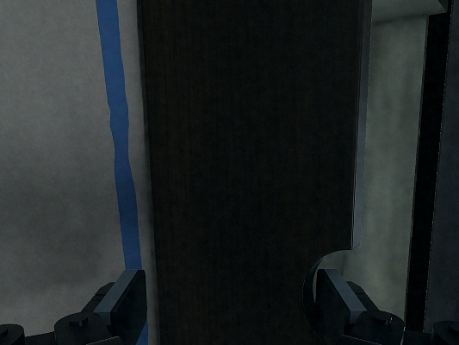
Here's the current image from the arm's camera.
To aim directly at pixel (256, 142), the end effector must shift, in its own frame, up.
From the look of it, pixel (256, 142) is 15.1 cm from the camera.
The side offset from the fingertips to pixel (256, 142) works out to 1.0 cm right.
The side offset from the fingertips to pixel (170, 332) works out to 3.2 cm left.
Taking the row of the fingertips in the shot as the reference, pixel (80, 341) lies below it.
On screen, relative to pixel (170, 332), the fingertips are higher.
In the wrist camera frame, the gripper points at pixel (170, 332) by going down.
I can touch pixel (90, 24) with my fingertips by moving 5.9 cm left, 10.5 cm up and 3.6 cm forward.
